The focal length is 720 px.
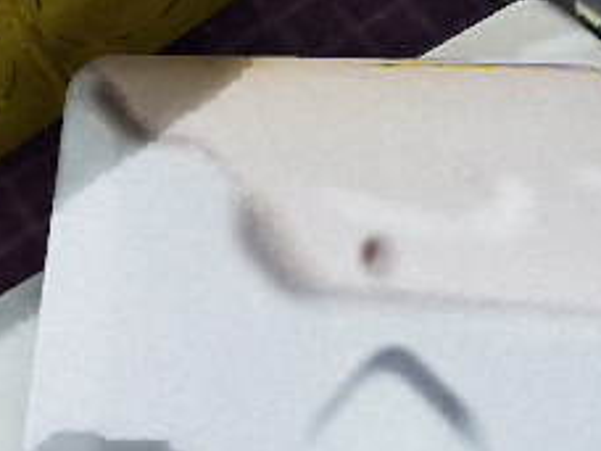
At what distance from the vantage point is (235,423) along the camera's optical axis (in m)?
0.079

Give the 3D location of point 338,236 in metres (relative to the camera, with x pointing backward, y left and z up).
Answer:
(-0.085, -0.005, -0.001)

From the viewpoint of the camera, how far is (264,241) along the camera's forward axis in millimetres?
86

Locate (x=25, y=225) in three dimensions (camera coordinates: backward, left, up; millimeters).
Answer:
(-112, 40, 0)

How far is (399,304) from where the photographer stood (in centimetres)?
8.2

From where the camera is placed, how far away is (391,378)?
79 millimetres

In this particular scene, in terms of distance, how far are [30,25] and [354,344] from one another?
0.190 ft

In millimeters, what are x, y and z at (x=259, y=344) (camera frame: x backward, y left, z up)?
(-82, 4, -13)

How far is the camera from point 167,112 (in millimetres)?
94

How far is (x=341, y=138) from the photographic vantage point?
0.090 metres

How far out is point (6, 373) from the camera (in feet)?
0.305

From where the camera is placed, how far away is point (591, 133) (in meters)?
0.086

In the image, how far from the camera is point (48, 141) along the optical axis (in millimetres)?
117

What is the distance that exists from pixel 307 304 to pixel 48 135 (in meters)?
0.057
